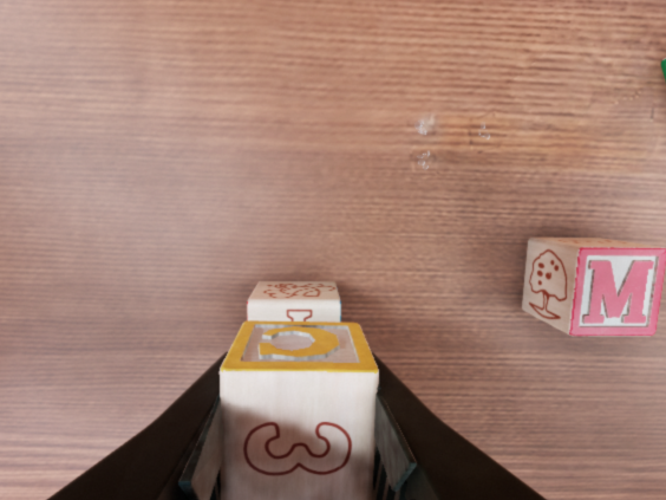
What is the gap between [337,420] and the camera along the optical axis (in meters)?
0.07

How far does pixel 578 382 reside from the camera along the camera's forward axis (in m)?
0.17

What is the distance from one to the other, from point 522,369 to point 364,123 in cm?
11.8

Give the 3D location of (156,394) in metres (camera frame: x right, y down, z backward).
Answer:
(-0.071, 0.058, -0.156)

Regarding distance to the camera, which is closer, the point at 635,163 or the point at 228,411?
the point at 228,411

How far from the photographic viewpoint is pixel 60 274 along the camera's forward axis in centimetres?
14.7

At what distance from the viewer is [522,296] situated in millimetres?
159

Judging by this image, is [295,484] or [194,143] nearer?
[295,484]

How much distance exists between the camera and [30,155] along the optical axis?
141 millimetres

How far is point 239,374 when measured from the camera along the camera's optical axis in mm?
70

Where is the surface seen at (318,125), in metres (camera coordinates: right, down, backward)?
(-0.006, -0.046, -0.146)

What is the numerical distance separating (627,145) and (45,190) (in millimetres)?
219

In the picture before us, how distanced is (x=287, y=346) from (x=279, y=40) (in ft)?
0.36

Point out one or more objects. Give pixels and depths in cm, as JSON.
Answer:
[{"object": "white cube", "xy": [320, 462], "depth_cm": 7.4}]

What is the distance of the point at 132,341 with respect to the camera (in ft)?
0.50

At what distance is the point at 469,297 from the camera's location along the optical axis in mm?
158

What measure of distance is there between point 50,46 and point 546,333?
21.5 cm

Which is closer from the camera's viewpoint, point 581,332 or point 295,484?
point 295,484
